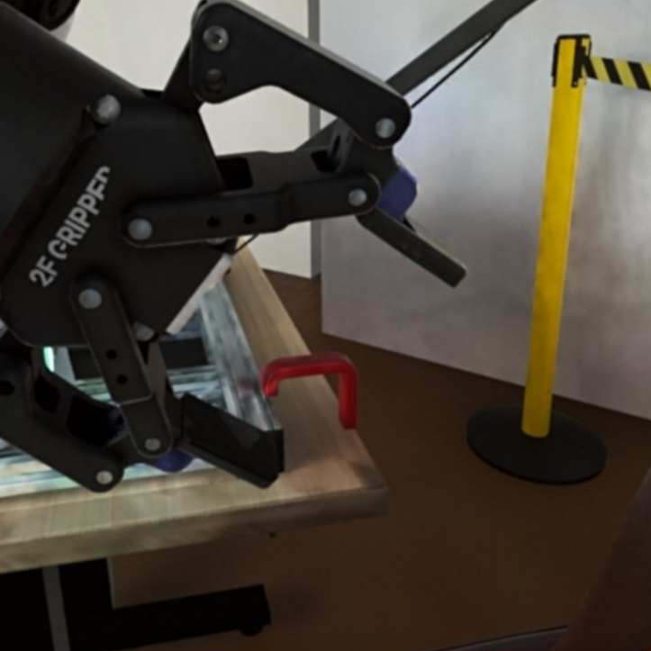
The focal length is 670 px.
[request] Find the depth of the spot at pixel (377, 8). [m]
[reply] Around 1.94 meters.
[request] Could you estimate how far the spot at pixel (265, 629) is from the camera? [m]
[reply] Around 1.35 meters.
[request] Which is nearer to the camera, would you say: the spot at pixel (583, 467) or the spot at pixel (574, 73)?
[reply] The spot at pixel (574, 73).
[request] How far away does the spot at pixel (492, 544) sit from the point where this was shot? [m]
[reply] Around 1.58 meters.
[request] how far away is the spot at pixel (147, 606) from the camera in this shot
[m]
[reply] Around 1.28 meters.
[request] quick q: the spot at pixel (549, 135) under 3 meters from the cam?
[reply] Yes.
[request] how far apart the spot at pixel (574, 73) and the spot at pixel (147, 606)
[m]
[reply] Around 1.39 meters.
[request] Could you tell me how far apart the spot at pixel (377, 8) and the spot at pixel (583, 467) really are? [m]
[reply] Around 1.37 meters.
